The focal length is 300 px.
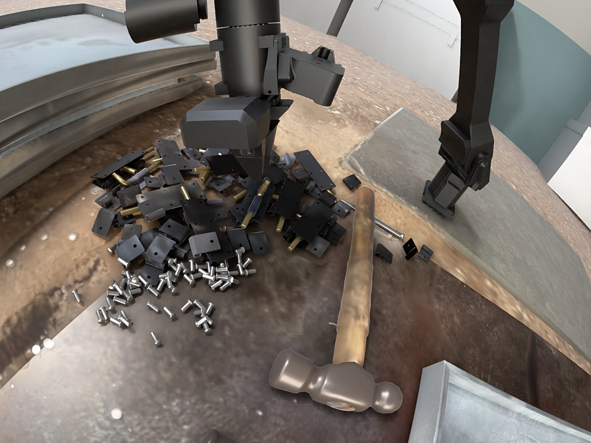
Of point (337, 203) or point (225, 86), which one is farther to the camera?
point (337, 203)

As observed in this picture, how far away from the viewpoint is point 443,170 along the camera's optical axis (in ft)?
1.459

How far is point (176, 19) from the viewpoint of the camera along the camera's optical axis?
7.53 inches

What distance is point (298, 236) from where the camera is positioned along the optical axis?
0.332 metres

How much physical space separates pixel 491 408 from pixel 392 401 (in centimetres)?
16.9

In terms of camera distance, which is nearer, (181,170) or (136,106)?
(181,170)

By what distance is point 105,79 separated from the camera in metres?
0.277

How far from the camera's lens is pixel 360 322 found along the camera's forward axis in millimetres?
249

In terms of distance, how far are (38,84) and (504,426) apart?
0.607 meters

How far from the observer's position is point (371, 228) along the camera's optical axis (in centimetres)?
35.8

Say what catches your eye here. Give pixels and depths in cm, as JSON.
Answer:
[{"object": "black barrel bolt", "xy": [292, 194], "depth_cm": 38.0}, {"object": "wooden handled hammer", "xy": [299, 375], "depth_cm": 19.9}, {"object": "metal hardware", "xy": [263, 187], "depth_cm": 33.6}, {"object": "rectangular metal plate", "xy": [307, 163], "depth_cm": 43.3}, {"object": "hinge keeper", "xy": [237, 237], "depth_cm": 30.4}]

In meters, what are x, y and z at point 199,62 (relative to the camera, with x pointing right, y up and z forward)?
(-0.169, 0.280, 0.463)

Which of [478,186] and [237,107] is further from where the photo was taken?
[478,186]

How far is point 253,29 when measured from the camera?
20.9 cm

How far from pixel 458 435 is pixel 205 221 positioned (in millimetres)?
334

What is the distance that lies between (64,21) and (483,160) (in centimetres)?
81.3

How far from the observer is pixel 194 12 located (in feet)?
0.626

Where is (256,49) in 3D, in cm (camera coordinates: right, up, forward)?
(-3.2, 14.2, 22.0)
